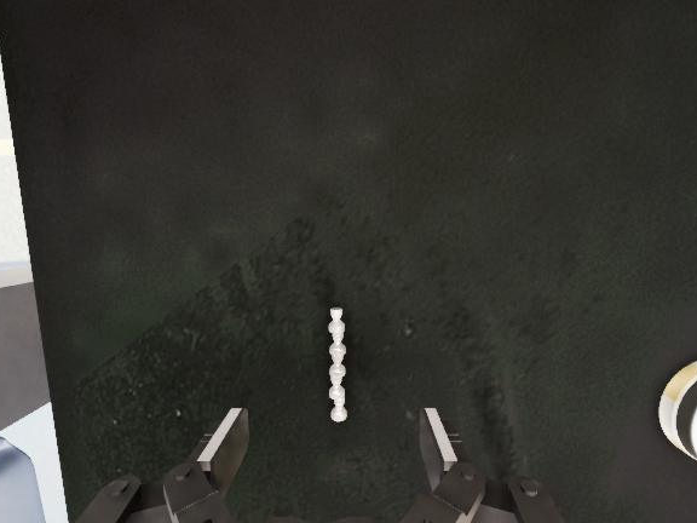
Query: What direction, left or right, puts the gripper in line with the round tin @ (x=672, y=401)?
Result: The lateral correction needed for the round tin @ (x=672, y=401) is to the right.
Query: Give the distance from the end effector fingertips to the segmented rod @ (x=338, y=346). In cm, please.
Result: The separation between the fingertips and the segmented rod @ (x=338, y=346) measures 5.6 centimetres.
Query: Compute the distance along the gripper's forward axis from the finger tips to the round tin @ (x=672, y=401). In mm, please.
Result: Projected onto the approach axis, the distance from the fingertips to the round tin @ (x=672, y=401) comes to 53 millimetres.
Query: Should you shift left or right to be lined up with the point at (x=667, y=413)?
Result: Relative to the end effector, the point at (x=667, y=413) falls on the right.
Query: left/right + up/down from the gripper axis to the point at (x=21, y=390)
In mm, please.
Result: To line the gripper up with the point at (x=21, y=390) in its own frame, it should move 339 millimetres left and 75 millimetres down.
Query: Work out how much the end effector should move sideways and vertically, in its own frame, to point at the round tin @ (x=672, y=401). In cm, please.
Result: In the gripper's own frame, pointing the fingers straight at the round tin @ (x=672, y=401) calls for a shift of 22.9 centimetres right and 2.3 centimetres down.
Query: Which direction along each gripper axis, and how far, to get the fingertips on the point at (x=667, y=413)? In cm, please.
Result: In the gripper frame, the offset from the fingertips to the point at (x=667, y=413) is 22.8 centimetres right, 3.3 centimetres down and 5.4 centimetres forward.
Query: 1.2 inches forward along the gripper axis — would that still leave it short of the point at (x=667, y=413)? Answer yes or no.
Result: yes
